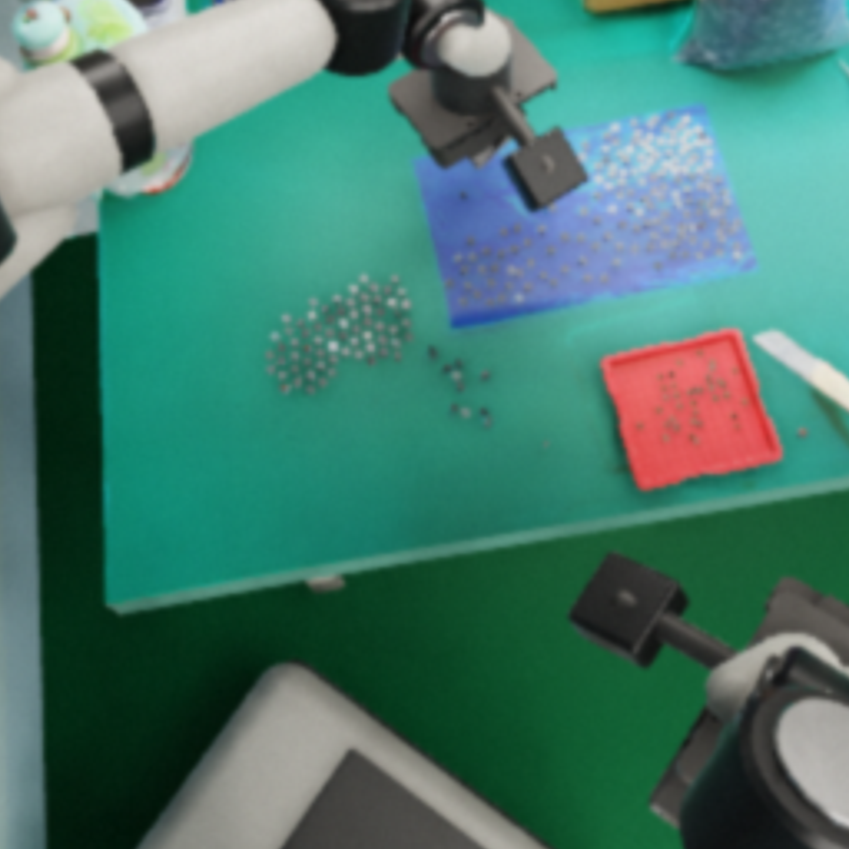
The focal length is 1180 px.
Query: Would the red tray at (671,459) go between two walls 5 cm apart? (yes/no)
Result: No
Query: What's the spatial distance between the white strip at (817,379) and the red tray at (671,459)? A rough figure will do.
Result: 12 cm
